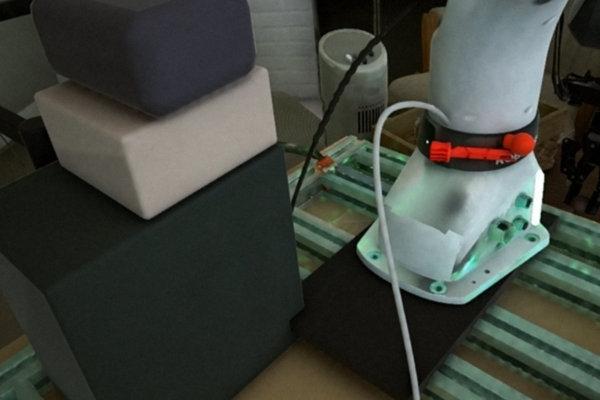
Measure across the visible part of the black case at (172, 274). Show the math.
Real size ≈ 24.8 cm
Edge pixels: (34, 350), (291, 210)
Size in pixels = √((291 - 34)² + (350 - 210)²) = 293 px
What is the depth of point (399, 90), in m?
1.678
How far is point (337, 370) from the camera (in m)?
0.560
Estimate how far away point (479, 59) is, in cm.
51.3
